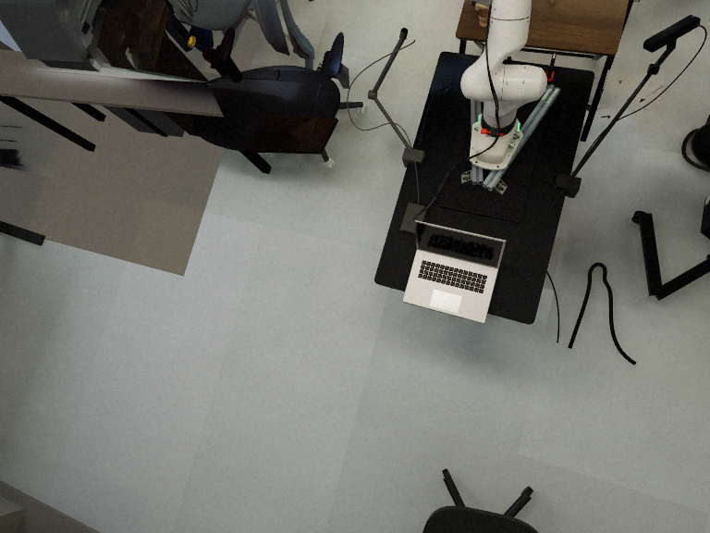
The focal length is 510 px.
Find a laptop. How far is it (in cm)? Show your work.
Pixel: (460, 286)
Edge pixels: (412, 263), (495, 282)
Size in pixels = √((495 - 412)² + (282 - 263)²) = 85 px
Physical size ≈ 30.9 cm
Depth = focal length × physical size / size in pixels = 510 × 30.9 / 85 = 185.4 cm
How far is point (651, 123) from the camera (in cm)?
255.8
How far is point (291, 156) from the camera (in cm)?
297.8
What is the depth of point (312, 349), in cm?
272.9
